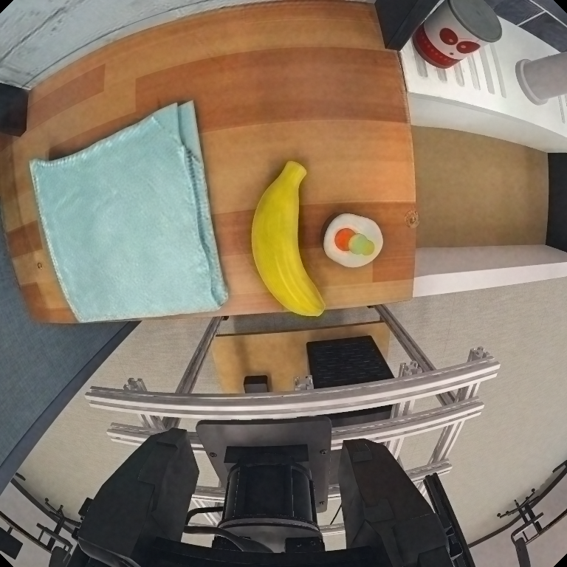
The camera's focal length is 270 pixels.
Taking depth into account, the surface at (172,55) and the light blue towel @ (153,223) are 13 cm apart.
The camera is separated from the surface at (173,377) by 87 cm.
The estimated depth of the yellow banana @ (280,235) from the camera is 16 cm.
